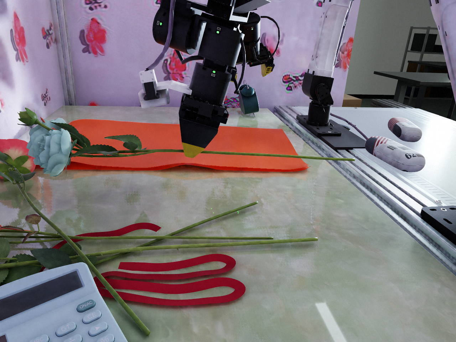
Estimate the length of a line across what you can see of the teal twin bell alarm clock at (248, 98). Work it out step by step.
Real size ≈ 9.7 cm
Opposite edges: (246, 83), (250, 113)
Apparent size = √((250 - 246)² + (113 - 83)²) = 30 px
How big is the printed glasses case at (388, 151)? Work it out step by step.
Real size ≈ 15.1 cm
Opposite edges: (365, 141), (423, 167)
Apparent size = √((423 - 365)² + (167 - 141)²) = 64 px
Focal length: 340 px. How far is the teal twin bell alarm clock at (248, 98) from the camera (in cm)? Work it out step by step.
Distance from the camera = focal length · real size / apparent size = 340 · 9.7 / 30 = 109.9 cm
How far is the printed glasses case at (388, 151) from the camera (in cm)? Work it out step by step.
Distance from the camera = focal length · real size / apparent size = 340 · 15.1 / 64 = 80.2 cm
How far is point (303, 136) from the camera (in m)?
0.999
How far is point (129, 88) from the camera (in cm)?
120.8
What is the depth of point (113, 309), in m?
0.344
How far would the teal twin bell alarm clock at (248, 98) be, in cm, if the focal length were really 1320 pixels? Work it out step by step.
Distance from the camera = focal length · real size / apparent size = 1320 · 9.7 / 30 = 426.8 cm
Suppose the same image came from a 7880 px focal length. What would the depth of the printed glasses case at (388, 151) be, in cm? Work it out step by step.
Distance from the camera = focal length · real size / apparent size = 7880 · 15.1 / 64 = 1859.2 cm
